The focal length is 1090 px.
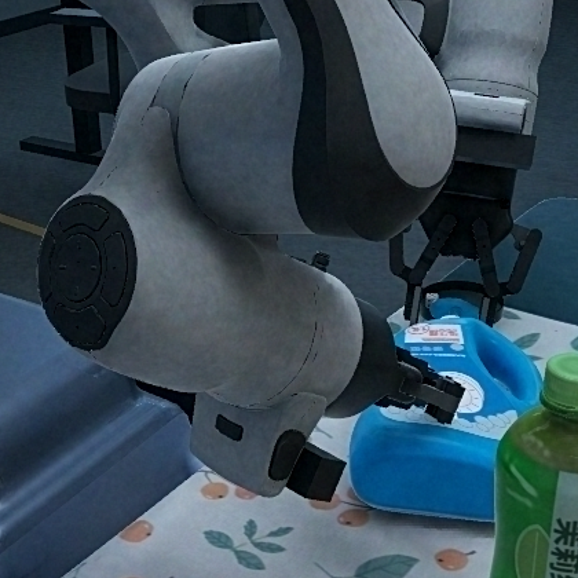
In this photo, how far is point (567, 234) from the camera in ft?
4.147

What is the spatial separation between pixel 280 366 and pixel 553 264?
690mm

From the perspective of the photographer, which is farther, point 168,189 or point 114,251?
point 168,189

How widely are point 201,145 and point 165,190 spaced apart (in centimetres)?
2.7

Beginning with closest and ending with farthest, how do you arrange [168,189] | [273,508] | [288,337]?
[168,189], [288,337], [273,508]

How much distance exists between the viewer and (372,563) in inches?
29.22

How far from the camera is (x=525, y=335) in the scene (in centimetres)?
104.3

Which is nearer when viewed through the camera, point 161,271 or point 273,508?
point 161,271

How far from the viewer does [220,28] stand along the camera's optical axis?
2.791 m

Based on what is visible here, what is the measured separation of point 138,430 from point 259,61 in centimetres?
54.2

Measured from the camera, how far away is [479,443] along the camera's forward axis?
75.5 cm

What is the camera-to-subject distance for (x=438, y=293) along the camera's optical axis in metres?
1.113

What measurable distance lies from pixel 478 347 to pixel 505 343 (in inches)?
0.92

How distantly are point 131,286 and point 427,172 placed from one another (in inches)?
5.61

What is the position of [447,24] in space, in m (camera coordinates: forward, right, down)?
(0.972, 0.139, -0.233)

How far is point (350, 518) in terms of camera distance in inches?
30.99

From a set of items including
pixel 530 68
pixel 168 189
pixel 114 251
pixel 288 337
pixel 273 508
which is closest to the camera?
pixel 114 251

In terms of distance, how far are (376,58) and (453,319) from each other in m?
0.472

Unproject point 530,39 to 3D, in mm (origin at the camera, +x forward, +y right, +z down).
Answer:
(946, 206, -213)

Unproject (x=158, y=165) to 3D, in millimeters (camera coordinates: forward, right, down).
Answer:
(522, -62, -59)

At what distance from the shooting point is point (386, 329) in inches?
25.51

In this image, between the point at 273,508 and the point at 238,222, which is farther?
the point at 273,508

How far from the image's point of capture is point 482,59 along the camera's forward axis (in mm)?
945
